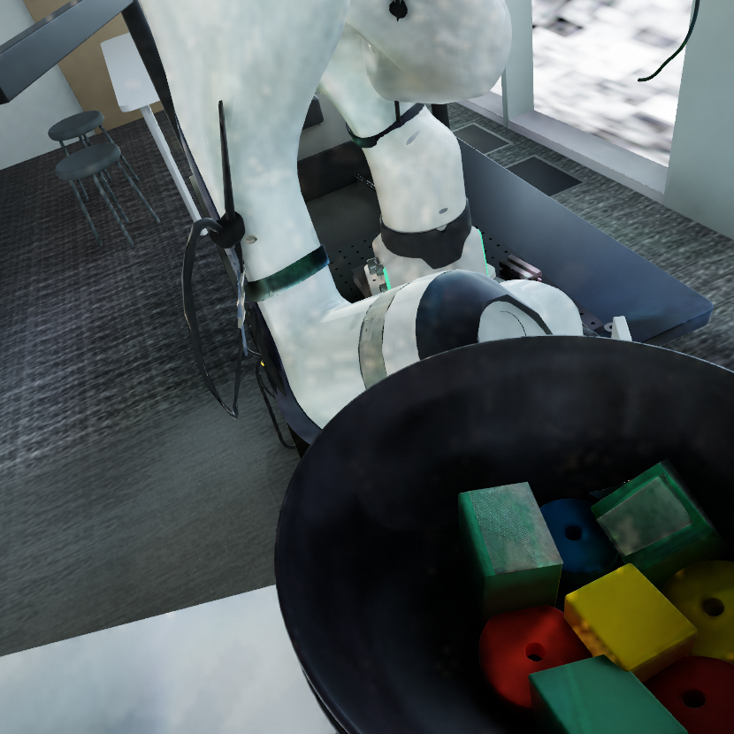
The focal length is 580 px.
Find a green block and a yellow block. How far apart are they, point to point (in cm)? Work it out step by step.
Green block: pixel (490, 550), depth: about 19.2 cm
Yellow block: pixel (606, 618), depth: about 18.1 cm
Offset in the image plane: about 3.9 cm
Depth offset = 19.2 - 18.1 = 1.1 cm
Distance = sqrt(offset in the image plane^2 + depth offset^2) = sqrt(3.9^2 + 1.1^2) = 4.1 cm
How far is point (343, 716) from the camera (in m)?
0.131
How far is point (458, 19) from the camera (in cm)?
52.0
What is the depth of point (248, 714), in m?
0.226
